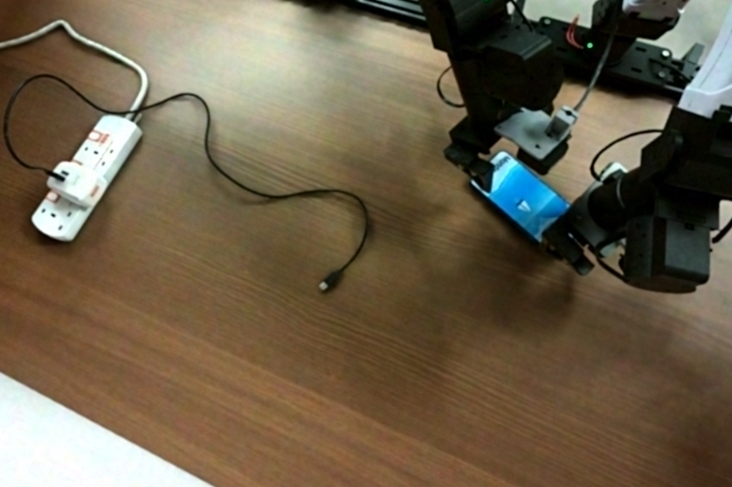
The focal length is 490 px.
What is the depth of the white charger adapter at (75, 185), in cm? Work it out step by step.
Actual size ≈ 5.0 cm
Endpoints: (69, 199), (85, 167)
Size in pixels = sqrt((85 - 69)^2 + (199 - 167)^2) = 36 px
Distance from the camera = focal length * actual size / size in pixels = 490 * 5.0 / 36 = 68.1 cm
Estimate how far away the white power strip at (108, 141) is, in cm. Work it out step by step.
Actual size ≈ 6.5 cm
Endpoints: (93, 131), (128, 154)
Size in pixels = sqrt((128 - 93)^2 + (154 - 131)^2) = 42 px
Distance from the camera = focal length * actual size / size in pixels = 490 * 6.5 / 42 = 75.8 cm
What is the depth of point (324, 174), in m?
0.738
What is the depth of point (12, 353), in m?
0.669
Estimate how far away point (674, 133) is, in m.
0.408
